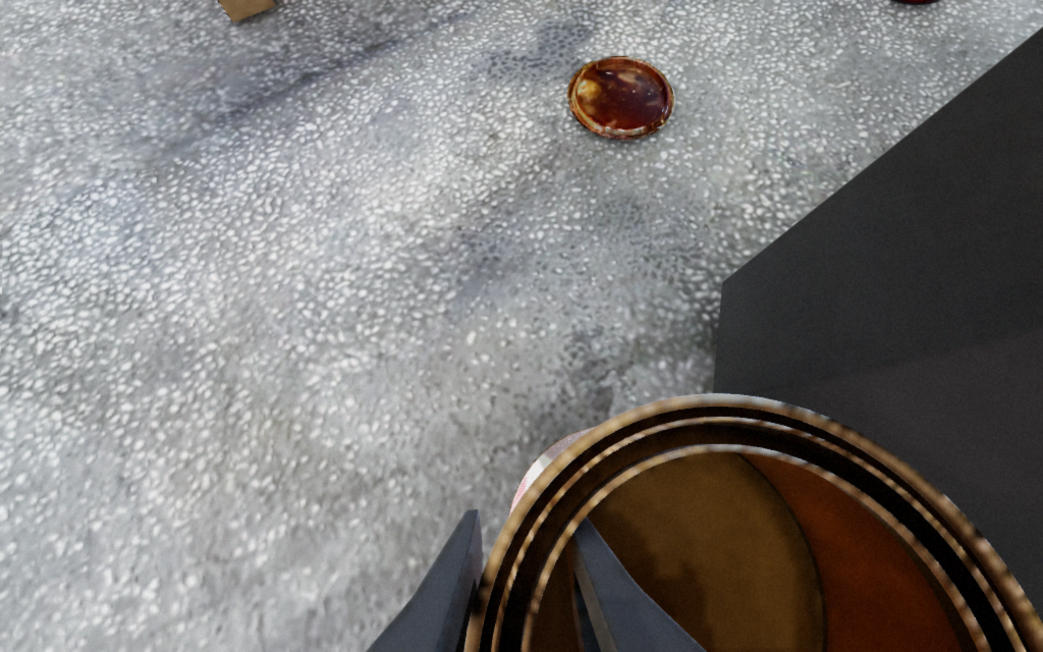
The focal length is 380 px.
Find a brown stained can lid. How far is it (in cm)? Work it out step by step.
Pixel: (594, 102)
Edge pixels: (567, 98), (675, 98)
Apparent span = 675 - 567 = 108 px
Physical span ≈ 10.8 cm
Distance = focal length · physical span / apparent span = 380 · 10.8 / 108 = 38.0 cm
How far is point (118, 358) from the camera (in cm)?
31.0
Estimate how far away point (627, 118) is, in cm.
37.5
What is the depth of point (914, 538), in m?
0.076
